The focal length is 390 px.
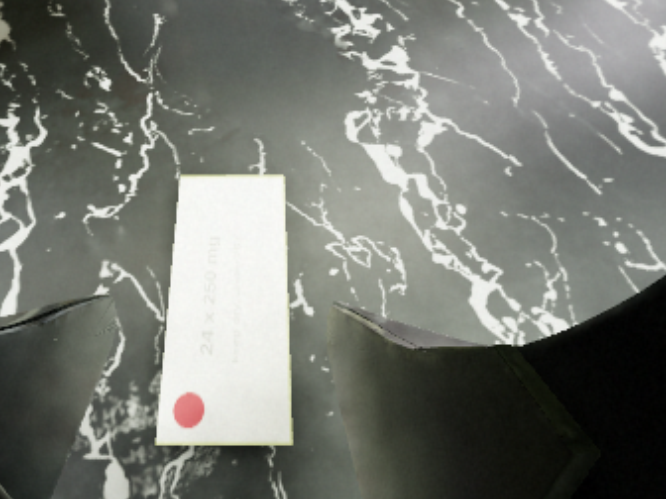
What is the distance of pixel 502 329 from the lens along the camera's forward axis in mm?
201

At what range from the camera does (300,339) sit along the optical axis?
18.2 cm

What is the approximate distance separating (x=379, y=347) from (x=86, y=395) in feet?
0.262

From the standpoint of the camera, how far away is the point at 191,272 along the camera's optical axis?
0.159 meters

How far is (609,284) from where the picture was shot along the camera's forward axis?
21.6 centimetres

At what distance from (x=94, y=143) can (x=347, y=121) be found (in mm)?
140

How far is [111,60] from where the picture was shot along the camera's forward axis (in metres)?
0.197

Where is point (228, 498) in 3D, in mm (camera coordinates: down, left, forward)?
(89, 44, 164)

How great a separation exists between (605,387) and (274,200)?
0.482ft

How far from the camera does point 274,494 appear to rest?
16.7cm

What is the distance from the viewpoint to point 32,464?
0.080 metres

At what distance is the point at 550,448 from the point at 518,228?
7.34 inches

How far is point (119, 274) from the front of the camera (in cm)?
17.2

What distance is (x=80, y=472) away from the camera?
0.505 ft

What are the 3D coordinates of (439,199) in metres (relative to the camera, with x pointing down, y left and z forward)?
(-0.030, -0.047, 0.212)

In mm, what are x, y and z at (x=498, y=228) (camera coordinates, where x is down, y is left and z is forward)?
(-16, -74, 213)
